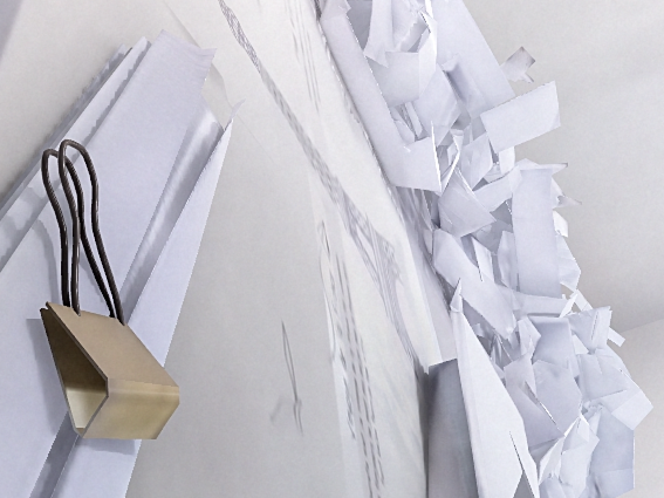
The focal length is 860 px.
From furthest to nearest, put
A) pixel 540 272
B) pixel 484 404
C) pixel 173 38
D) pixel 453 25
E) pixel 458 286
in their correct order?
pixel 540 272 → pixel 453 25 → pixel 458 286 → pixel 484 404 → pixel 173 38

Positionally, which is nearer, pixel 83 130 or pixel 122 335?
pixel 122 335

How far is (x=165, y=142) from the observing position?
0.232 meters

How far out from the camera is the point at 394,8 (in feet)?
2.603

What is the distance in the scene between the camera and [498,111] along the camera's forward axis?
0.866 meters

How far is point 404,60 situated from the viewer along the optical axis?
2.414 ft

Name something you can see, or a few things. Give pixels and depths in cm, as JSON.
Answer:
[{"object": "gold binder clip", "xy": [111, 390], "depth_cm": 14.3}, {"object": "bent paper strip", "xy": [335, 16], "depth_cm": 73.5}, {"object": "white paper scrap", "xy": [508, 305], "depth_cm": 96.6}]

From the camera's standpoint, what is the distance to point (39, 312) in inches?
5.93

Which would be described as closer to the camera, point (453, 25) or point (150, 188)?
point (150, 188)

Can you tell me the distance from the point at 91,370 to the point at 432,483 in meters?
0.346

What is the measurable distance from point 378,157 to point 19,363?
647mm

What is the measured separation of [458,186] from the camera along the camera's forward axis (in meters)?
0.858

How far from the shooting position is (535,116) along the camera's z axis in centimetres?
88.0

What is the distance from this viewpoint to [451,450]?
494 millimetres

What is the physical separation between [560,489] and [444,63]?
0.560m

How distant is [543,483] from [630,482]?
0.301 m

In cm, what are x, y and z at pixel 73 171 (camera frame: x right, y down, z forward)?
(-5.4, -1.6, 17.9)

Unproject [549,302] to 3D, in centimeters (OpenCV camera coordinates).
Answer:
(23.8, 6.0, 97.5)
